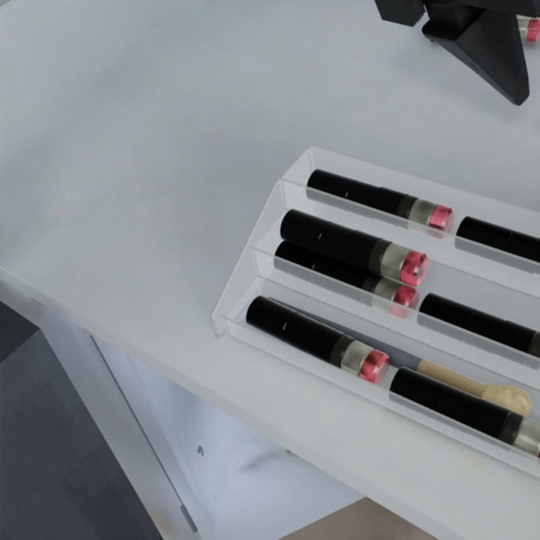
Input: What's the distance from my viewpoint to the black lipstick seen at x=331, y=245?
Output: 384 millimetres
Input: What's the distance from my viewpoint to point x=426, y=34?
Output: 414 millimetres
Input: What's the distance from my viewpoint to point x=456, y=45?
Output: 403 millimetres
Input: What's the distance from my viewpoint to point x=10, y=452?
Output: 461 millimetres
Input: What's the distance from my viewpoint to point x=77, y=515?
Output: 548 millimetres
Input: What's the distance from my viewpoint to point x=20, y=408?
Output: 453 millimetres
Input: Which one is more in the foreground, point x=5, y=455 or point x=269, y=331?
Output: Point x=269, y=331
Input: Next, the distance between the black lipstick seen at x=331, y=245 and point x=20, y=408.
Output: 223 millimetres
